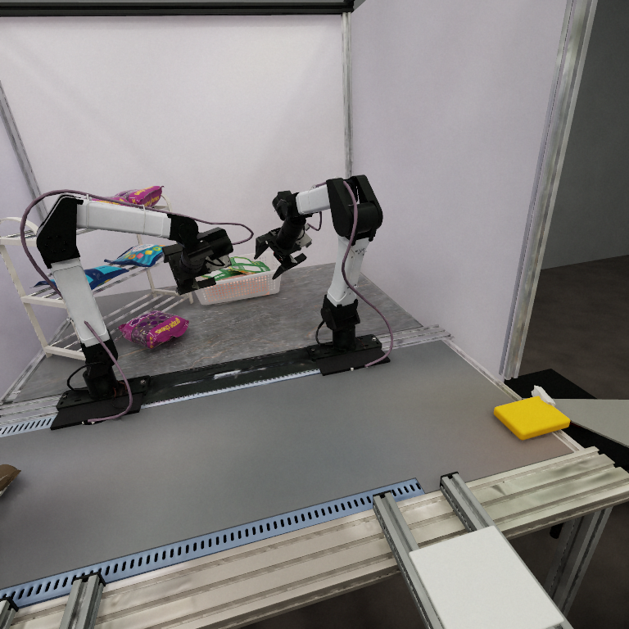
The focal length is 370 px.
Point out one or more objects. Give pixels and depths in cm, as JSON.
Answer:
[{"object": "yellow rectangular block", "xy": [551, 419], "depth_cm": 70.6}, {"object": "white plastic basket", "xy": [276, 284], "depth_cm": 140.7}, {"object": "purple candy bag", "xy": [138, 331], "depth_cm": 108.3}, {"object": "blue candy bag", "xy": [153, 251], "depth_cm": 121.4}]

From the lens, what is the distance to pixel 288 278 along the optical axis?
5.196ft

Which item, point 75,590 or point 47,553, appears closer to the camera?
point 75,590

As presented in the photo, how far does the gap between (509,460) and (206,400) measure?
0.63 metres

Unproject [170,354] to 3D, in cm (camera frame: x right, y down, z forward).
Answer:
(-41.4, 11.4, 107.2)

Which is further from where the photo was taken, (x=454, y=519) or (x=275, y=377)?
(x=275, y=377)

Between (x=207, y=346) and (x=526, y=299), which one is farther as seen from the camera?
(x=207, y=346)

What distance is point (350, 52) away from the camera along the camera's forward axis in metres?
1.40

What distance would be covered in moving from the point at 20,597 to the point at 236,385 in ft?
1.64

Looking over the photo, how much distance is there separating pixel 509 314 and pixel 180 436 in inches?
29.50

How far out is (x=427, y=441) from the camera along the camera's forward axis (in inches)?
27.84

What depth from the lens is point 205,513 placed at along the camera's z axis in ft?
1.97

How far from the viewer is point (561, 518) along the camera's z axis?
0.58 m

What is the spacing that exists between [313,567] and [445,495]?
234mm

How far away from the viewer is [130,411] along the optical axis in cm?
83.5

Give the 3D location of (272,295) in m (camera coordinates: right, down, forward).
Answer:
(-0.161, -0.074, 1.423)

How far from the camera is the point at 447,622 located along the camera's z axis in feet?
1.39

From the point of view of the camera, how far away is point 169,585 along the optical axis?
0.51 metres
